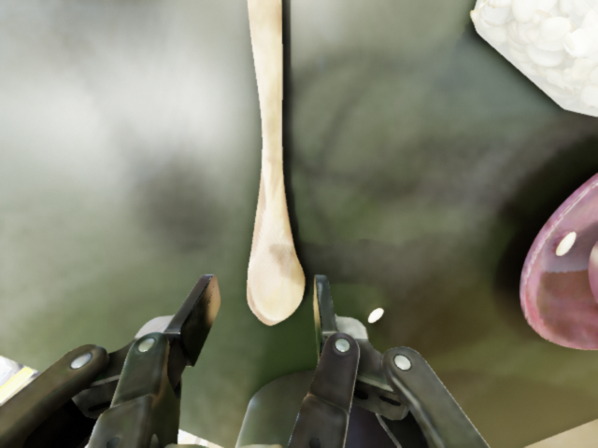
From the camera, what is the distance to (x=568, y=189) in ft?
0.517

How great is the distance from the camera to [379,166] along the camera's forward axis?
0.151 metres

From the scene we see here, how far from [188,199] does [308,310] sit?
140mm

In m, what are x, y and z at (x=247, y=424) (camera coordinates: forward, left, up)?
(0.222, 0.052, -0.202)

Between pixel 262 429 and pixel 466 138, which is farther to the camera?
pixel 262 429

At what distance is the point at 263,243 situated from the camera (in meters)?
0.163

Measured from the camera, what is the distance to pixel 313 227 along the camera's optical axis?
0.170 m

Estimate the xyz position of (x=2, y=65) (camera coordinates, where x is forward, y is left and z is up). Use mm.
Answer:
(129, 173, 92)

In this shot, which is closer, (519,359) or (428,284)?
(428,284)

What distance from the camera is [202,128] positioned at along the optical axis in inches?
5.59

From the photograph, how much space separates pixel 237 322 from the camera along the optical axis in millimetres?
210

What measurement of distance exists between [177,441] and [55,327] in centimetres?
24.2

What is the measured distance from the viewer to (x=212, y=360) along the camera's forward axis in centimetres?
23.2

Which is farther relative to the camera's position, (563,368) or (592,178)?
(563,368)

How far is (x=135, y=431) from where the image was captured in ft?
0.169

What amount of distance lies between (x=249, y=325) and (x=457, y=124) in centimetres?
23.0

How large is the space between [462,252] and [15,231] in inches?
13.90

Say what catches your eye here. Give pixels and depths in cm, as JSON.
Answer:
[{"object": "light brown wooden spoon", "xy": [280, 283], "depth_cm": 18.6}]
